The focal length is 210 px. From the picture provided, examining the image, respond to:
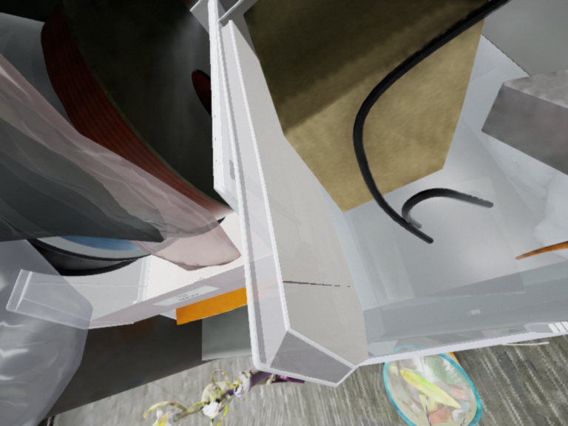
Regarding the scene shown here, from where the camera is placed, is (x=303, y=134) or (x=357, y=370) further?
(x=357, y=370)

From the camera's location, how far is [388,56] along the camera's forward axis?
8.7 cm

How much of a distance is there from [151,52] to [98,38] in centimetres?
3.4

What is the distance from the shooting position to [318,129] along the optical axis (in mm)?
103

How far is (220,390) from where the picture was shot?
0.67 meters

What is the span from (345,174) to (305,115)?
5.6cm

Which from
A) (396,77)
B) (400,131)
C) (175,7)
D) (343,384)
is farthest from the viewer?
(343,384)

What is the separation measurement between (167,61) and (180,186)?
0.280 ft

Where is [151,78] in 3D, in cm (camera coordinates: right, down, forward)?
(-7.6, -7.7, 11.9)

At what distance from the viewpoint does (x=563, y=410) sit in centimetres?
78.4

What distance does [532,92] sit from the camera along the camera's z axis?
0.12 meters

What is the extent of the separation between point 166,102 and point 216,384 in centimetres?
86.3

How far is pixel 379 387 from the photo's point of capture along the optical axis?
3.491 ft

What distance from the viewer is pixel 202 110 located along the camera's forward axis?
15.5cm

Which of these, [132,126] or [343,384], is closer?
[132,126]

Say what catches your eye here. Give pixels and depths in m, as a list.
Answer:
- black wire [391,77]: 0.074 m
- decoration [212,399]: 0.651 m

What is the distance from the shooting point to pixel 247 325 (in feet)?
1.13

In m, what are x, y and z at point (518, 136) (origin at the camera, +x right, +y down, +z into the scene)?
(0.158, -0.052, 0.139)
